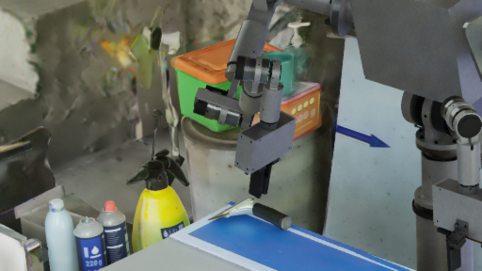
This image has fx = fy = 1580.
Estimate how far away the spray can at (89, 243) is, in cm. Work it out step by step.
Actual size ≈ 6.4 cm
Endpoints: (75, 245), (104, 242)
Size in the image = √((104 - 75)² + (245 - 242)²) = 29 px
Distance = focal length · actual size / size in the image = 1580 · 6.4 / 29 = 348.7 cm
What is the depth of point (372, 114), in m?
4.466
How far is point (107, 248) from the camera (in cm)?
355.6
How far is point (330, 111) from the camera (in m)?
4.775
